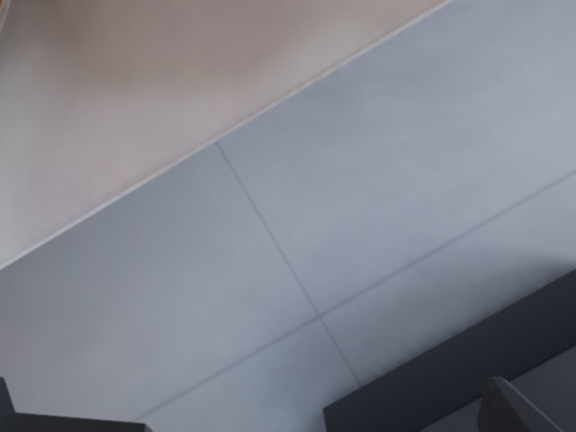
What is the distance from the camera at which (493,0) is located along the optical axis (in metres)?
1.013

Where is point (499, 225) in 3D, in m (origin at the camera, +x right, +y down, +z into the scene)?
(0.341, 0.015, 1.056)

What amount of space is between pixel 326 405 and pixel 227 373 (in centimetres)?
17.3

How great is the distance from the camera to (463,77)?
3.368 feet

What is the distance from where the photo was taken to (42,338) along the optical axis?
3.507ft

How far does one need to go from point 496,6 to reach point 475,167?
25.0 centimetres

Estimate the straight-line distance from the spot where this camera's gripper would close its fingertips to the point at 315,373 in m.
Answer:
0.972

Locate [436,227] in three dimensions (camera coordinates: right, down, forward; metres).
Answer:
(0.240, 0.018, 1.055)

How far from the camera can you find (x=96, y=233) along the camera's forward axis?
104.9 centimetres

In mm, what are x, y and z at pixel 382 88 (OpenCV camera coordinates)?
(149, -200, 1027)

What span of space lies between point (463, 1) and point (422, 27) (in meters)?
0.073

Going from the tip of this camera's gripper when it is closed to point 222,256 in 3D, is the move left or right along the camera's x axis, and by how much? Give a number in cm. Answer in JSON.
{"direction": "left", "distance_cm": 9.7}

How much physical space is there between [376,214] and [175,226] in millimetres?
325

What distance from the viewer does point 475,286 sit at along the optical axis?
106.8 centimetres

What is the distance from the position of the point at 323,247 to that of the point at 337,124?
0.197 metres

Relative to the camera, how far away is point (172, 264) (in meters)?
1.057

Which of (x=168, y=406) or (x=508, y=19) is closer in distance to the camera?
(x=508, y=19)

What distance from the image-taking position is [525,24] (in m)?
1.018

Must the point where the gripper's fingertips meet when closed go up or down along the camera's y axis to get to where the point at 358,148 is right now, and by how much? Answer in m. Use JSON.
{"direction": "up", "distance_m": 0.146}

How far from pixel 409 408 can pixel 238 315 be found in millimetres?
317

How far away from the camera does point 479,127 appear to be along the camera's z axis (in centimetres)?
103.6

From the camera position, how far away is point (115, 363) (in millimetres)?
1076

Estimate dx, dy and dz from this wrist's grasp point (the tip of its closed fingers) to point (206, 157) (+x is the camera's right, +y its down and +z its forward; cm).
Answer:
(-12.1, -13.2, 89.9)
